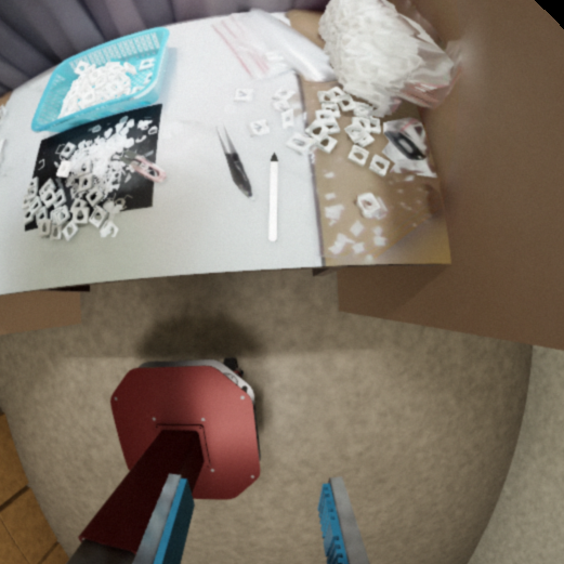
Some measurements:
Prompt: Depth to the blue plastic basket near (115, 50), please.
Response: about 0.366m

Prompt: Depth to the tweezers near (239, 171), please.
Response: about 0.393m

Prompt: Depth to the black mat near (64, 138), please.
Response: about 0.387m

